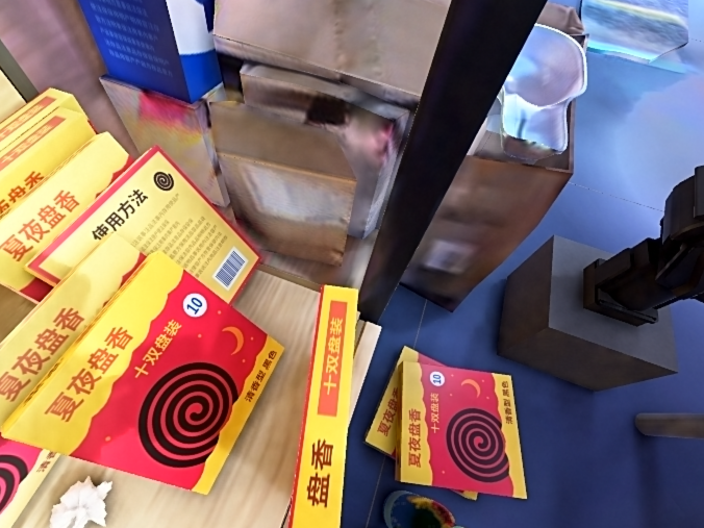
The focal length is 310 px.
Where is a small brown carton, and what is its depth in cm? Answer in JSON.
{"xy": [292, 190], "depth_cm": 26.8}
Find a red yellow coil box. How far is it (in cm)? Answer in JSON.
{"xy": [327, 357], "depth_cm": 17.1}
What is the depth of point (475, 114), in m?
0.136
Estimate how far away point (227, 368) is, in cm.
25.2
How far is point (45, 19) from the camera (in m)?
0.237
